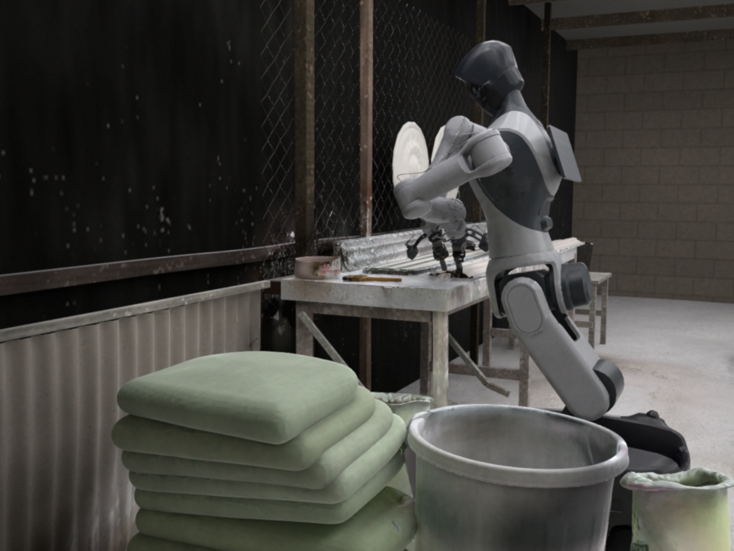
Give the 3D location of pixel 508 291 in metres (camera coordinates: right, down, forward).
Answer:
(0.461, 0.053, 2.625)

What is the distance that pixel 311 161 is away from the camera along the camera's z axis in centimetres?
316.4

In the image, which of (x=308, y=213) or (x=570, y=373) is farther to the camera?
(x=308, y=213)

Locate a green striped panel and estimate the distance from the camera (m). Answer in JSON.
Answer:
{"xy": [394, 267], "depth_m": 3.209}

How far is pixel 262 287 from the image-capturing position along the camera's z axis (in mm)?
2937

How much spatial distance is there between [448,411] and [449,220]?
0.880 m

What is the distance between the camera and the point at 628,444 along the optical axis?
275.7 cm

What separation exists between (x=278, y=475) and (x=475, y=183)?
135.6 centimetres

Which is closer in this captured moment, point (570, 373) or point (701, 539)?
point (701, 539)

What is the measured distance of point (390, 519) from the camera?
1.820 meters

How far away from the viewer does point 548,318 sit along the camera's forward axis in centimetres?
258.9

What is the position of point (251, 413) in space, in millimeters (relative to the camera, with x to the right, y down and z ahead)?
(-222, 265, 1553)

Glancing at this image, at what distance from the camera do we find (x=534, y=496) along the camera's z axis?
5.472 feet

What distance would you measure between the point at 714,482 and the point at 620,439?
19.38 inches

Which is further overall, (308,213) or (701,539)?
(308,213)

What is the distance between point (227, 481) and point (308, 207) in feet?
5.314

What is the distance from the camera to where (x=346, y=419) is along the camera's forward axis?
174.0 cm

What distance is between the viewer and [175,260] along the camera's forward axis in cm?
277.9
